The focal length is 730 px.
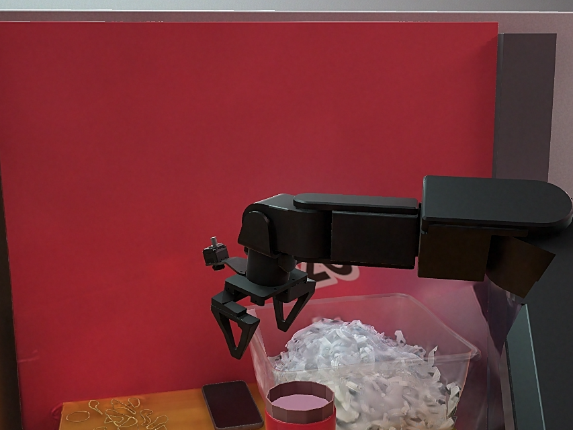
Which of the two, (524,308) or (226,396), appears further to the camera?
(226,396)

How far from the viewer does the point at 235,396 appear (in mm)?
1216

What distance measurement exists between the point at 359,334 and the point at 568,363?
0.507m

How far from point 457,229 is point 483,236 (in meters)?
0.030

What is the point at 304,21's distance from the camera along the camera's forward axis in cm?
122.3

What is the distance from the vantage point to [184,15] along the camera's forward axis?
117.9cm

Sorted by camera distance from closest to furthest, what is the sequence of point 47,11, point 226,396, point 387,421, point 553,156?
point 387,421 < point 47,11 < point 226,396 < point 553,156

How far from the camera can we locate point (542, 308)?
721 millimetres

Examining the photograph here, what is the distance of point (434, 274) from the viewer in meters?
0.853

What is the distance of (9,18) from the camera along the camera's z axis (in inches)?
44.20

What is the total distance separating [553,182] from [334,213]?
27.64 inches

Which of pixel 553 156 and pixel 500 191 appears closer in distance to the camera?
pixel 500 191

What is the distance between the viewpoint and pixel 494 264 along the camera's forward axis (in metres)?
0.847

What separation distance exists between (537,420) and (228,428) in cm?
58.2

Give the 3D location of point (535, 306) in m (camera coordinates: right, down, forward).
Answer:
(0.248, 0.092, 0.724)

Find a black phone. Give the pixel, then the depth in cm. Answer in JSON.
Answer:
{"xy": [238, 403], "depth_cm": 119.1}

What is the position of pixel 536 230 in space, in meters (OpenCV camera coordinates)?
(0.272, 0.017, 0.788)
